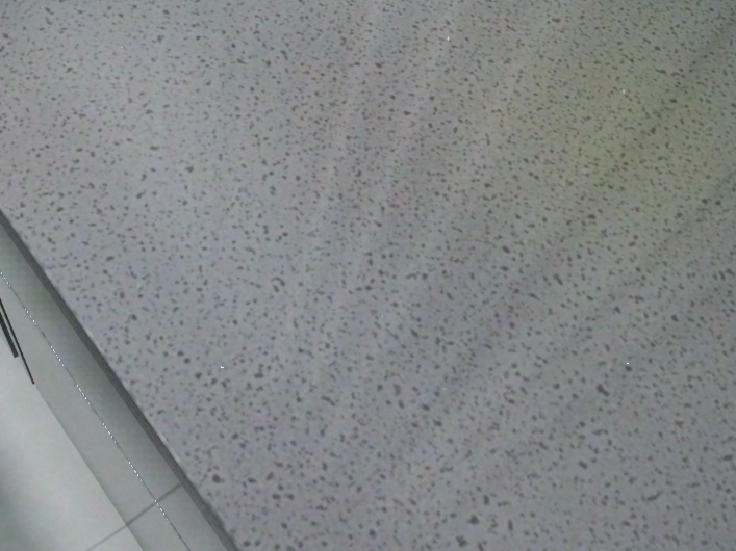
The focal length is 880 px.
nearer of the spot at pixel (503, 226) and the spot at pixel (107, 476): spot at pixel (503, 226)
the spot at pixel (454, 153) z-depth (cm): 44.2
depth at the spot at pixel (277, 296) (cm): 38.6
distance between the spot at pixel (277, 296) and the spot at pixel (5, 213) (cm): 12.8
